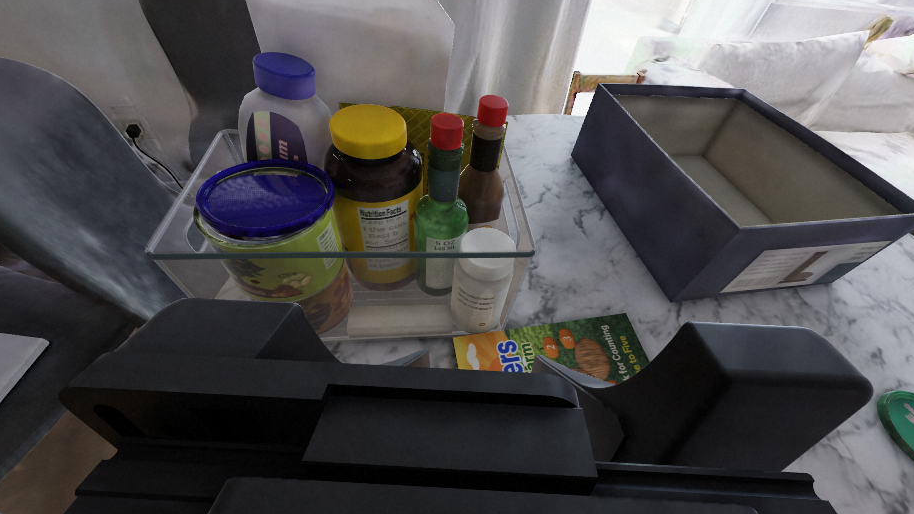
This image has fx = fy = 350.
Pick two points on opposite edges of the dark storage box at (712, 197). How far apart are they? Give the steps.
Physical size: about 38.8 cm
Edges: (585, 116), (837, 278)
Size in pixels = sqrt((837 - 585)^2 + (278 - 116)^2) = 300 px
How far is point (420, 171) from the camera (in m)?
0.284
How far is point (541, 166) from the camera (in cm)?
55.4
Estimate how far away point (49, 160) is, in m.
0.516
